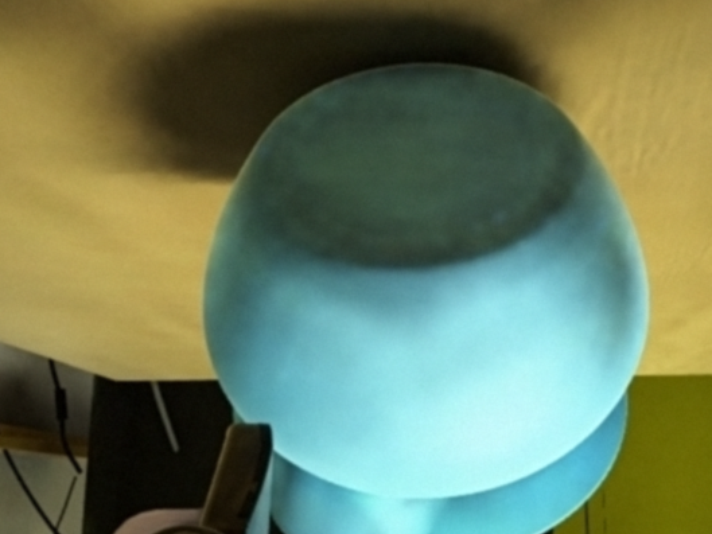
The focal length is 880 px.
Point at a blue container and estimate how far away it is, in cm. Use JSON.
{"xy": [411, 371], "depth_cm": 15.7}
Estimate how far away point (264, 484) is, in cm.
13.3
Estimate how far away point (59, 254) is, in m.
0.350
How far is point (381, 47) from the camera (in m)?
0.190
